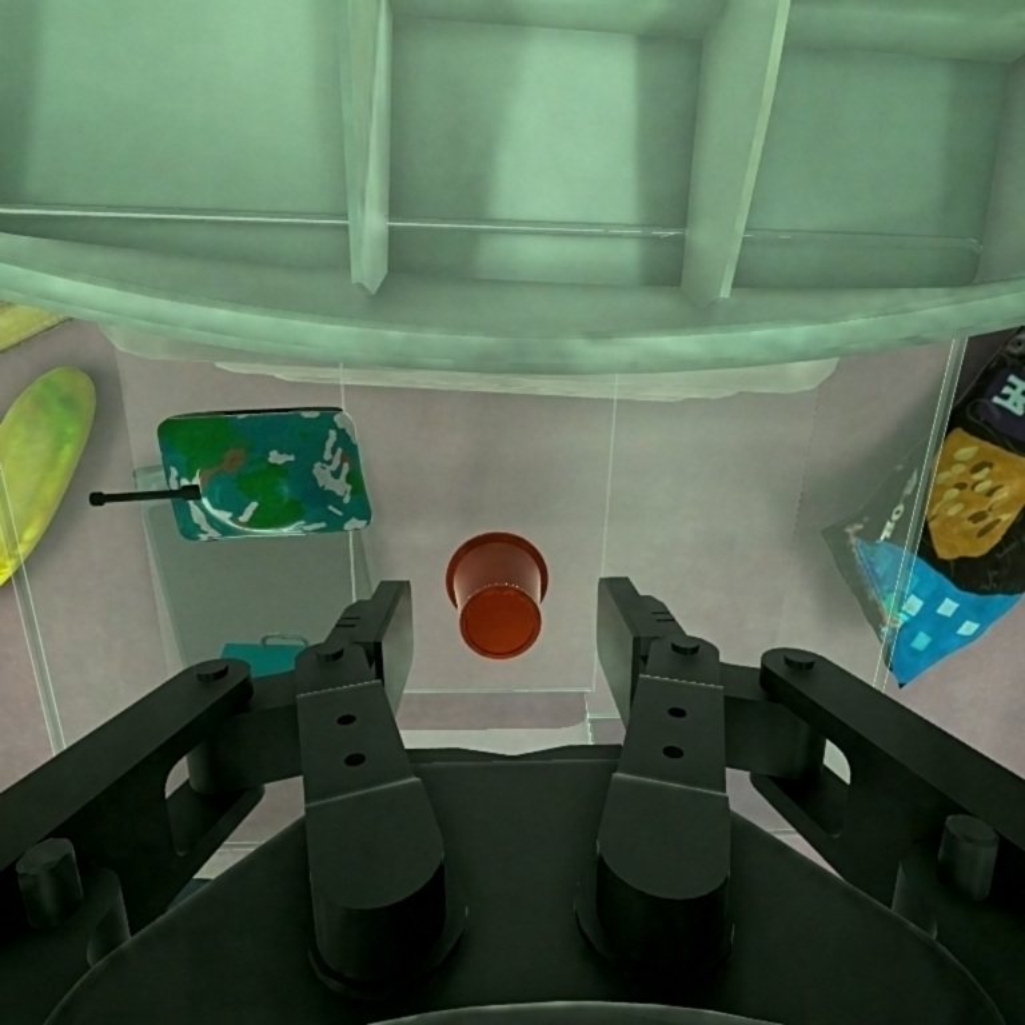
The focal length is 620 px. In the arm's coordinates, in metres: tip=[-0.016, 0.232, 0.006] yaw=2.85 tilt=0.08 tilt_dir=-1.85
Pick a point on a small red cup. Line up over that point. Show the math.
Small red cup: pixel (479, 577)
Where the gripper would land: (504, 611)
Gap right in the picture ≈ -0.006 m
Gap up in the picture ≈ 0.007 m
Picture right, in the arm's axes = (cos(yaw), sin(yaw)) = (cos(2.85), sin(2.85)) = (-0.958, 0.287)
Picture up, in the arm's axes = (-sin(yaw), cos(yaw)) = (-0.287, -0.958)
Move = gap right × picture right + gap up × picture up = -0.006 × (-0.958, 0.287) + 0.007 × (-0.287, -0.958) = (0.004, -0.008) m
Goal = tip + move = (-0.016, 0.232) + (0.004, -0.008) = (-0.012, 0.224) m
Length of the move = √(0.004² + (-0.008)²) = 0.009 m
Already lined up (within 0.02 m)? 0.009 < 0.02, so yes
